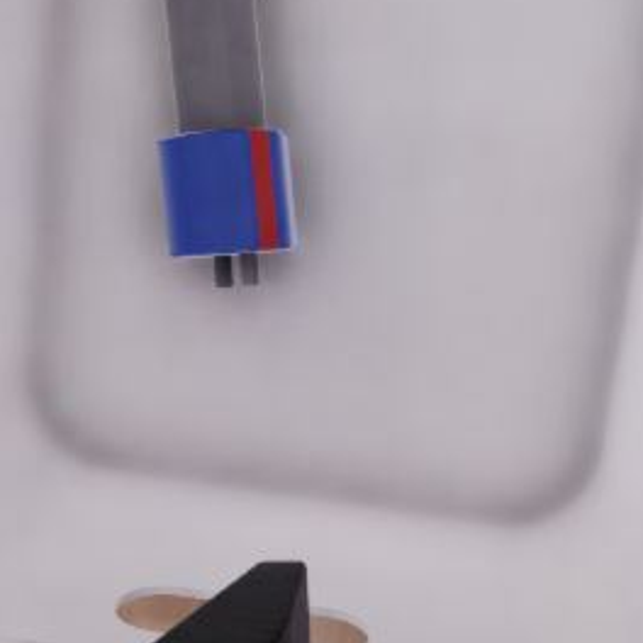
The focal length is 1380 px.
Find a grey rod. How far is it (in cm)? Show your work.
Position in the image: (208, 40)
Edge pixels: (160, 139), (271, 129)
Apparent size = √((271 − 160)² + (139 − 129)²) = 111 px
Actual size ≈ 2.0 cm
Depth = focal length × actual size ÷ apparent size = 1380 × 2.0 ÷ 111 = 24.9 cm
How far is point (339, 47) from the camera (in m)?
0.255
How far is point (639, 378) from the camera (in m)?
0.242
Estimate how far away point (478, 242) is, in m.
0.262
